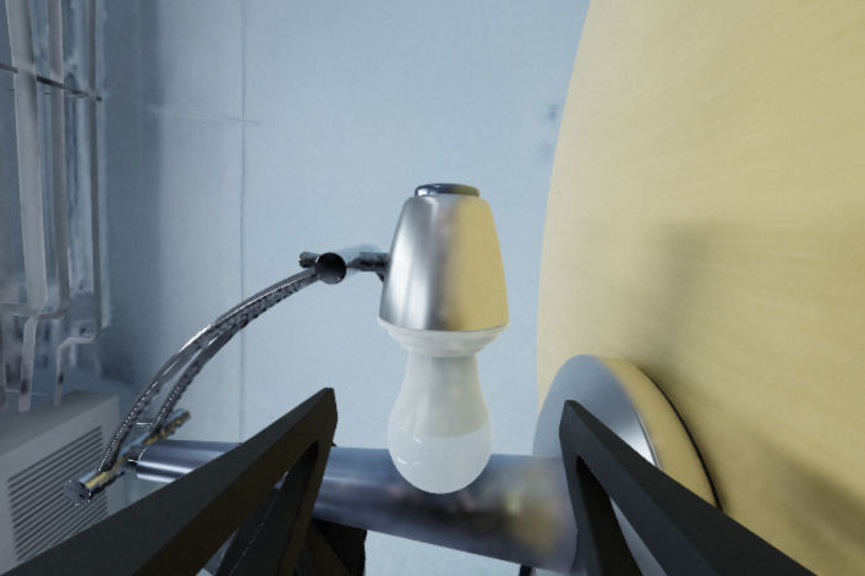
how far do I still have to push forward to be even with the surface at (824, 135)
0.022 m

How far in the gripper's pointing direction does the surface at (434, 461) lie beyond the fingertips?
0.011 m

The surface at (824, 135) is to the right of the end effector, true?
(a) No
(b) Yes
(b)

Can you tell me how I should move the hand, sideways, vertically and forward or back, to get to the surface at (746, 21)?
(a) right 0.103 m, down 0.114 m and forward 0.072 m
(b) right 0.103 m, up 0.114 m and forward 0.072 m
(c) left 0.103 m, up 0.114 m and forward 0.072 m
(d) left 0.103 m, down 0.114 m and forward 0.072 m
(b)

